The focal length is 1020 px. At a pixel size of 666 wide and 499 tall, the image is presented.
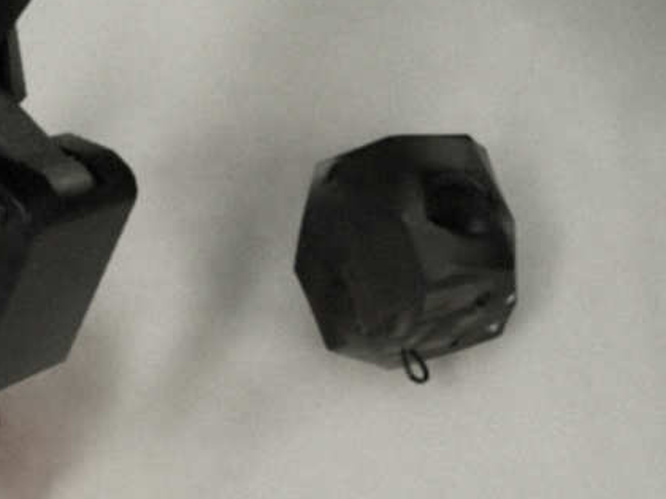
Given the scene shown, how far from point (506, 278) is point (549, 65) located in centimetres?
13.2

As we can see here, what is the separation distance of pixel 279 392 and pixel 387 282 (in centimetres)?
6.1

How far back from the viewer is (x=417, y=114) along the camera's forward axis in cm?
37.7

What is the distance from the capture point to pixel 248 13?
0.410m

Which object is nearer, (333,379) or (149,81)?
(333,379)

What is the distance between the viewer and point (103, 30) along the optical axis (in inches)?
16.03

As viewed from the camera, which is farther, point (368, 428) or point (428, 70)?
point (428, 70)

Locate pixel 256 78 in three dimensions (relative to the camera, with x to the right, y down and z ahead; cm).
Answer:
(-2.9, -6.5, 39.0)

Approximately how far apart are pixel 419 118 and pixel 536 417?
4.89 inches

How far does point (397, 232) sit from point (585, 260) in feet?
0.285

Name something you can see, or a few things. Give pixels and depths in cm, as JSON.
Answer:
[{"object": "small black block", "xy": [446, 278], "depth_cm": 27.7}]

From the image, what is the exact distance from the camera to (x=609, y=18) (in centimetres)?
40.2

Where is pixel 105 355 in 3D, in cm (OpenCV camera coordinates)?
(-7.2, 3.4, 32.7)

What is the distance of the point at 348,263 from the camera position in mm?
284

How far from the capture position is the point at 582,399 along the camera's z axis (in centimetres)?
31.1

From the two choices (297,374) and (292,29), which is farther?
(292,29)

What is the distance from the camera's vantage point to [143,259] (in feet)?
1.137

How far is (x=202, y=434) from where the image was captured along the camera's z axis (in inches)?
12.21
